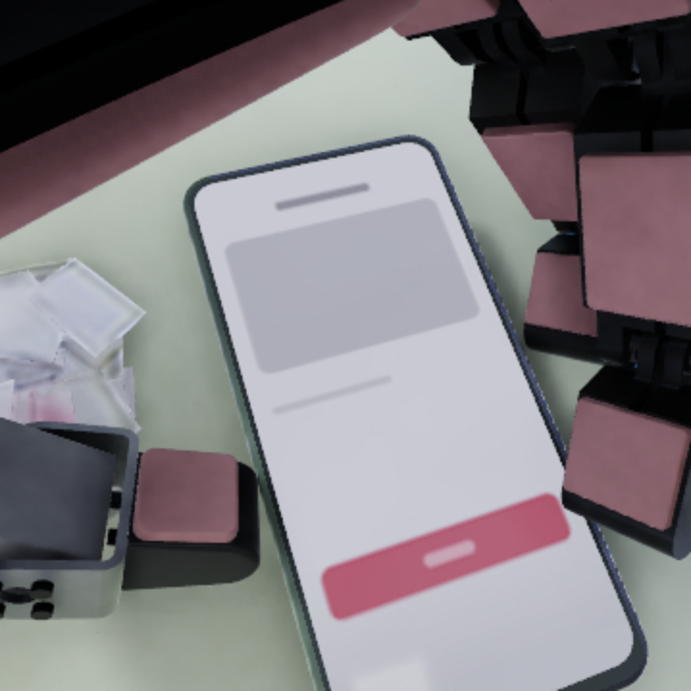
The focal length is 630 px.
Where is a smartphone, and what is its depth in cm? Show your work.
Pixel: (399, 514)
Endpoints: (260, 492), (550, 412)
Size in pixels = √((550 - 260)² + (492 - 412)²) = 301 px
True size ≈ 7.6 cm
Depth = focal length · true size / size in pixels = 630 · 7.6 / 301 = 15.9 cm
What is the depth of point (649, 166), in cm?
10.2
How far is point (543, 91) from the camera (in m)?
0.126
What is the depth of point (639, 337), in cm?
13.1
